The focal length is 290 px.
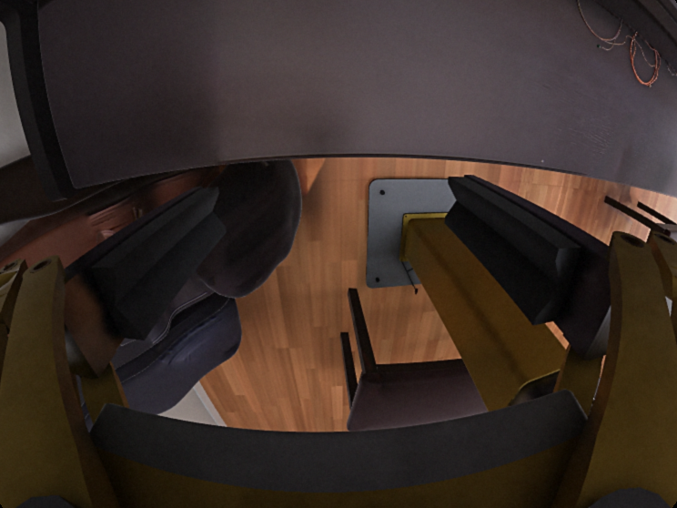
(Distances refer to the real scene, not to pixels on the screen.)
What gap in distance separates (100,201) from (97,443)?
2.132 ft

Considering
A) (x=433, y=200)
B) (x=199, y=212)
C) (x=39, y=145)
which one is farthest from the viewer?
(x=433, y=200)

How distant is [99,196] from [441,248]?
0.907 metres

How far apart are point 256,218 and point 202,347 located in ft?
1.342

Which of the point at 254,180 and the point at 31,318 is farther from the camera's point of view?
the point at 254,180

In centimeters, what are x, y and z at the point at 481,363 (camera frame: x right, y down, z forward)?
(30.7, 23.5, 54.0)

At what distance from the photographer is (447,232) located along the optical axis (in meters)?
0.906

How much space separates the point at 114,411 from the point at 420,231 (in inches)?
37.36

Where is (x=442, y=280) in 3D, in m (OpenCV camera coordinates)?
(0.281, 0.073, 0.746)

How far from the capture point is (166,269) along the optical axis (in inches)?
2.89

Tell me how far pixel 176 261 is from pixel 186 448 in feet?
0.240

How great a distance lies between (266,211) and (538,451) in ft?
2.357

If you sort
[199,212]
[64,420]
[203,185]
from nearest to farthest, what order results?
1. [64,420]
2. [199,212]
3. [203,185]

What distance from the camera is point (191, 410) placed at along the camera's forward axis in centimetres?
127.8

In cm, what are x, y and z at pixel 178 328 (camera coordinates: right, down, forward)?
(-41.8, 19.5, 66.5)

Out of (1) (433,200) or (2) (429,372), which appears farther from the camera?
(1) (433,200)

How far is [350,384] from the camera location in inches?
41.40

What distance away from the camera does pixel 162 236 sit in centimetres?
6.8

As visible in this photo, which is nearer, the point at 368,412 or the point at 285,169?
the point at 285,169

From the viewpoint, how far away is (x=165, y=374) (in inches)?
24.45

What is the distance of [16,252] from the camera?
27.1 cm

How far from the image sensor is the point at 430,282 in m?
0.832

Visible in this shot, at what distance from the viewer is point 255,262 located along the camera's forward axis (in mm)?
715
